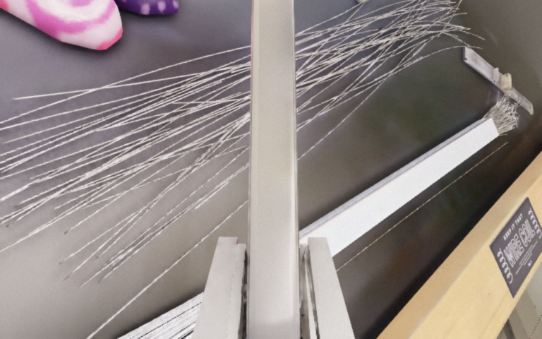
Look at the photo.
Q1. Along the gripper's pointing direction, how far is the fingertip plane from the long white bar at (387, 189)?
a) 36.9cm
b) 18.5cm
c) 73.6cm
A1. b

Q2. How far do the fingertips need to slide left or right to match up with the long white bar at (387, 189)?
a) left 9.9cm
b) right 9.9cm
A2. b

